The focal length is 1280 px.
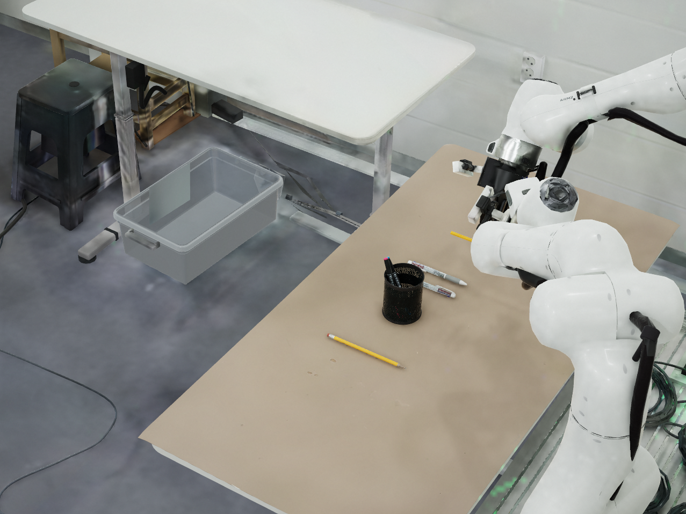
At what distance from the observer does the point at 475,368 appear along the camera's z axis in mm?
2533

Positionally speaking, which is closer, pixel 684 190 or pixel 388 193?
pixel 388 193

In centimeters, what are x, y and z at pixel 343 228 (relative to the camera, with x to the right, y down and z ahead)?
(0.2, -9.8, 436.3)

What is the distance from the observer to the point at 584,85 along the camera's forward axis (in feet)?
13.363

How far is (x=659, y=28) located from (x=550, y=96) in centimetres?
152.8

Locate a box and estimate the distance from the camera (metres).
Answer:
[196,234], 4.311 metres

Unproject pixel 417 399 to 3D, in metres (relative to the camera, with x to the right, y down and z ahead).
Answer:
(0.143, 0.274, 2.461)

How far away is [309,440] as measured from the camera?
2371mm

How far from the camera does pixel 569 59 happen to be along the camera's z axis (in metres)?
4.052

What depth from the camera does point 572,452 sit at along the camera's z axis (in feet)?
6.209

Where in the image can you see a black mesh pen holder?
(406, 302)

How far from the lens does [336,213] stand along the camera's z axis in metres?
4.404

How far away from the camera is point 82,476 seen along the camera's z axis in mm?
3468

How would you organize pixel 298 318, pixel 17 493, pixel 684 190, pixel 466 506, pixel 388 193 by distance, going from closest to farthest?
pixel 466 506 < pixel 298 318 < pixel 17 493 < pixel 388 193 < pixel 684 190

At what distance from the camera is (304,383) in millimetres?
2488

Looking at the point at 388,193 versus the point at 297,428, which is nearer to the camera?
the point at 297,428

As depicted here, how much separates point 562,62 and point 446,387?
1875 mm

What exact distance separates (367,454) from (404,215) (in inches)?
29.42

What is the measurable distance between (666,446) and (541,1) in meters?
1.845
